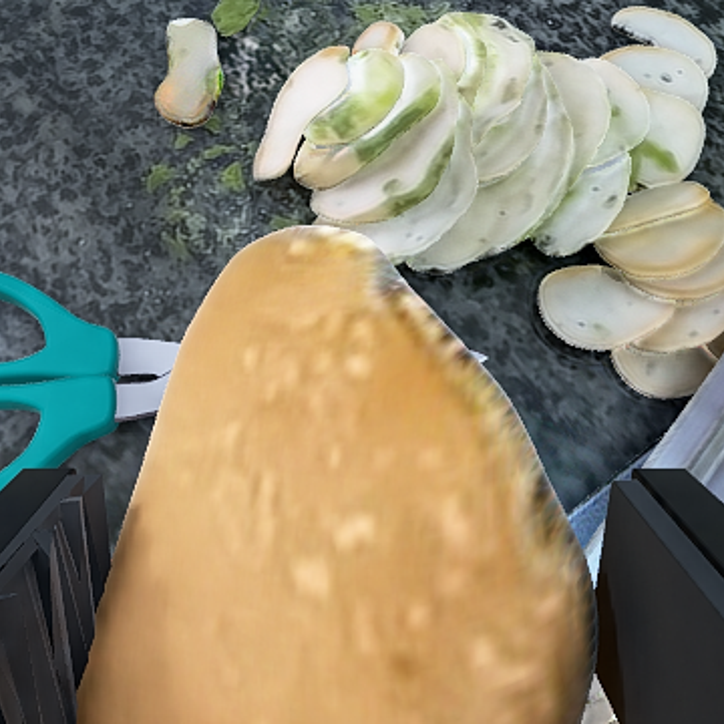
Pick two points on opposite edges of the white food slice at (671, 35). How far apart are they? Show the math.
Real span ~ 4.9 cm
Endpoints: (621, 10), (715, 58)
Span in the image = sqrt((715 - 621)**2 + (58 - 10)**2) = 106 px
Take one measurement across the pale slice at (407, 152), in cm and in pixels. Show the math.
Real span ~ 6.3 cm
Endpoints: (344, 223), (458, 95)
Span in the image = sqrt((458 - 344)**2 + (223 - 95)**2) = 171 px
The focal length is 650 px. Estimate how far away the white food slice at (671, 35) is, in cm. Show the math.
Distance = focal length * real span / span in the image = 650 * 4.9 / 106 = 30.0 cm
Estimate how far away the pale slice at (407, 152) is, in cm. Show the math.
Distance = focal length * real span / span in the image = 650 * 6.3 / 171 = 23.9 cm
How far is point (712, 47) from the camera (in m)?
0.30
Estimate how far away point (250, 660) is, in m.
0.07
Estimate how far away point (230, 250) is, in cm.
25.4
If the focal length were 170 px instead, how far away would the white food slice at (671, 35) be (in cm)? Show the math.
Distance = focal length * real span / span in the image = 170 * 4.9 / 106 = 7.9 cm
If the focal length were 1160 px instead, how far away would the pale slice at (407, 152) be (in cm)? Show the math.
Distance = focal length * real span / span in the image = 1160 * 6.3 / 171 = 42.7 cm
